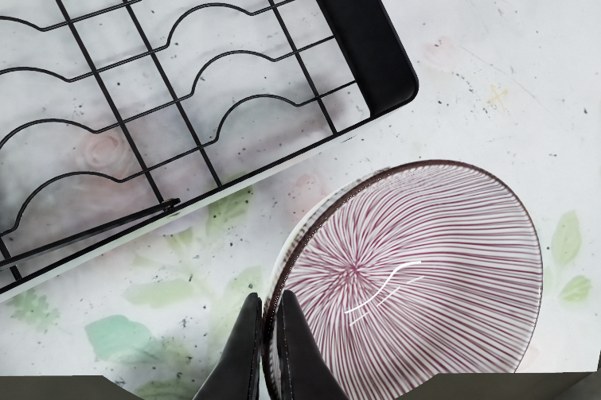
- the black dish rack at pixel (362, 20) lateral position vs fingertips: 56 mm to the right.
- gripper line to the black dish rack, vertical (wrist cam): 84 mm up.
